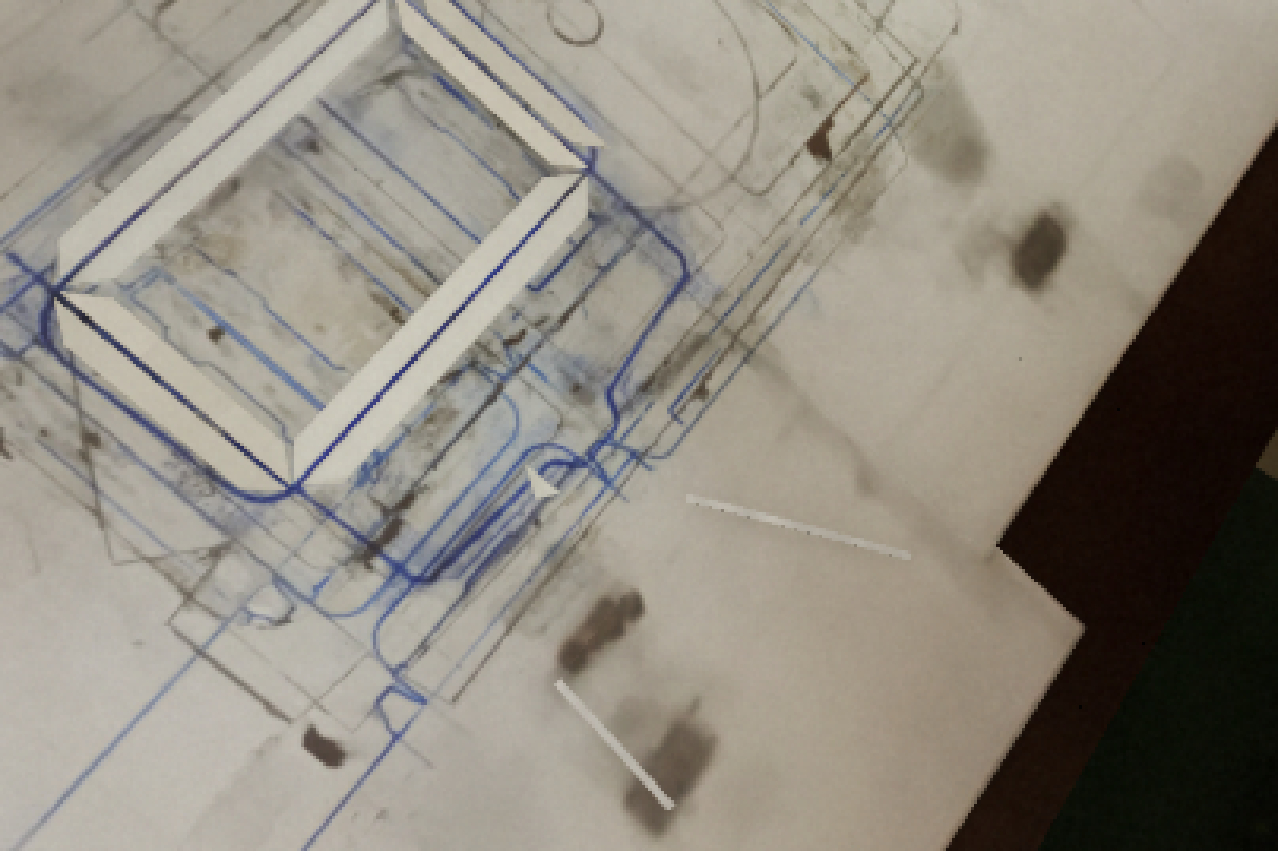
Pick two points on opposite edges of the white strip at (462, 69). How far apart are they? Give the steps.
Actual size ≈ 7.9 cm
Opposite edges: (398, 11), (570, 167)
Size in pixels = sqrt((570 - 398)^2 + (167 - 11)^2) = 232 px
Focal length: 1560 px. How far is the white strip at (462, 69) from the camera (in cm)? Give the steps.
Depth = focal length * actual size / size in pixels = 1560 * 7.9 / 232 = 53.1 cm
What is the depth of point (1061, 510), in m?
0.602
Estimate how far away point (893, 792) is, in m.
0.544
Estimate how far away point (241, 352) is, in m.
0.492
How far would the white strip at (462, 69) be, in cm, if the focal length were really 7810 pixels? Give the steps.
Depth = focal length * actual size / size in pixels = 7810 * 7.9 / 232 = 265.9 cm
